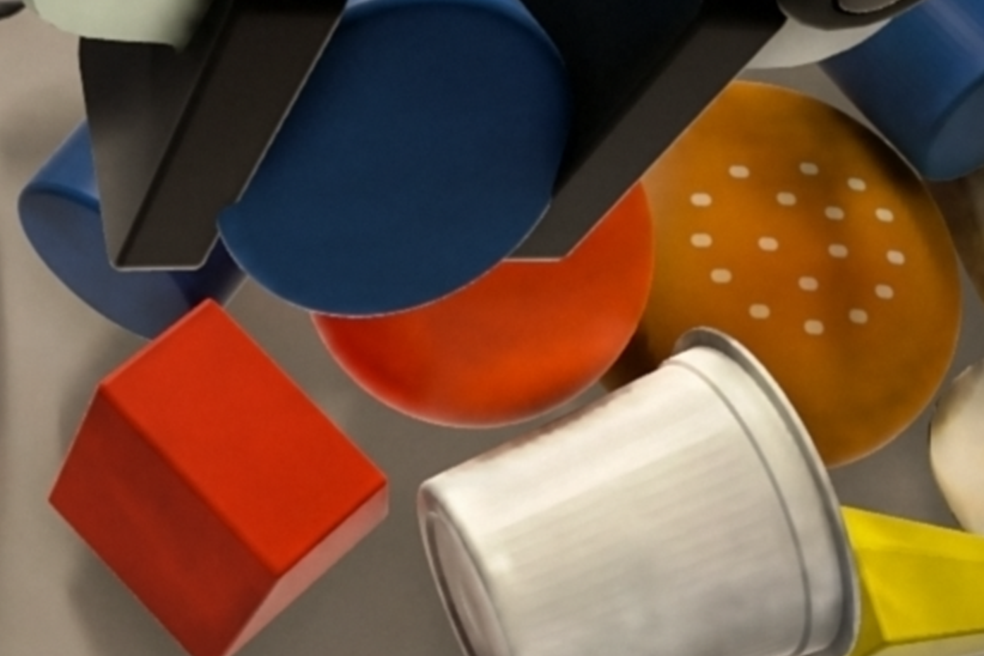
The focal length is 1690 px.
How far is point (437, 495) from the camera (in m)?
0.224
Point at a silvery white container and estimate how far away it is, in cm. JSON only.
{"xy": [662, 572], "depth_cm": 21.5}
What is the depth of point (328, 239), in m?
0.129
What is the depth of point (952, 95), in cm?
25.8
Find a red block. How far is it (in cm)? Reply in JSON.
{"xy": [193, 440], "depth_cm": 22.1}
